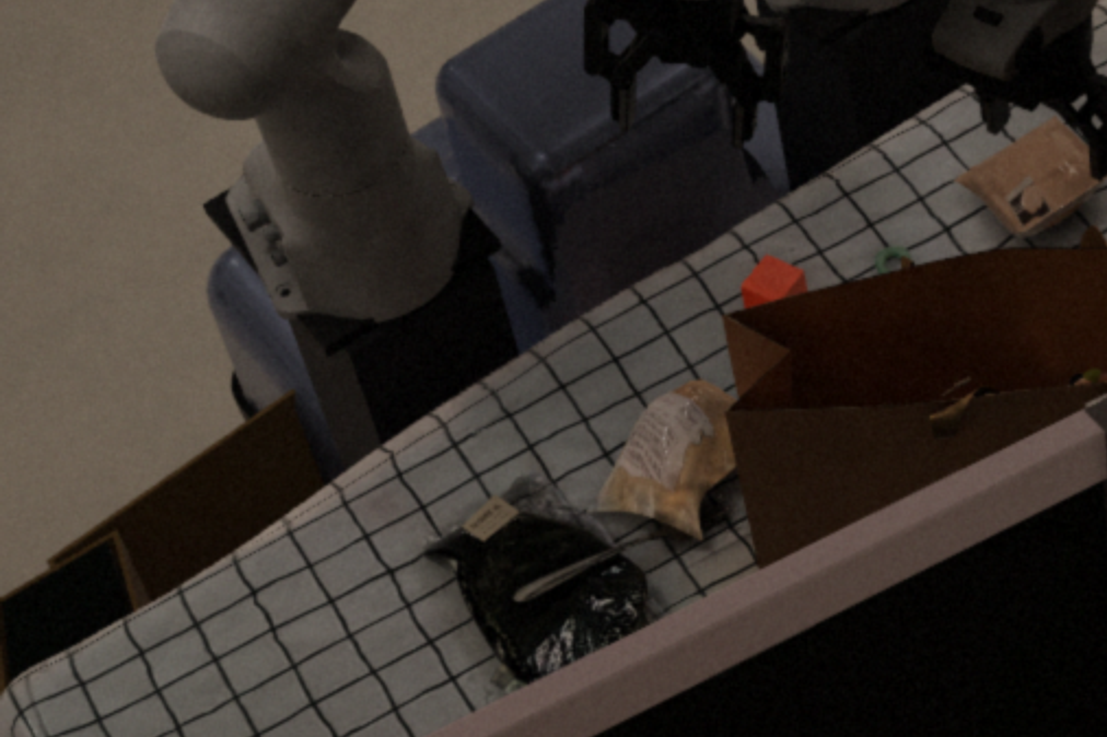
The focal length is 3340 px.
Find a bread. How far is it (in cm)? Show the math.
Position in the image: (653, 455)
Endpoints: (648, 516), (708, 383)
Size in pixels = sqrt((708 - 648)**2 + (516 - 383)**2) = 146 px
Real size ~ 11.5 cm
Distance from the camera = focal length * real size / size in pixels = 3340 * 11.5 / 146 = 263.1 cm
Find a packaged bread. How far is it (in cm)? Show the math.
Position in the image: (1033, 202)
Endpoints: (995, 215), (1076, 134)
Size in pixels = sqrt((1076 - 995)**2 + (215 - 134)**2) = 115 px
Real size ~ 9.6 cm
Distance from the camera = focal length * real size / size in pixels = 3340 * 9.6 / 115 = 278.8 cm
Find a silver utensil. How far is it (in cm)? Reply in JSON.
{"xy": [548, 578], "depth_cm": 247.4}
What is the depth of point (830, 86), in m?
2.92
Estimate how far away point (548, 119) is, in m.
2.80
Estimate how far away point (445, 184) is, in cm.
271.4
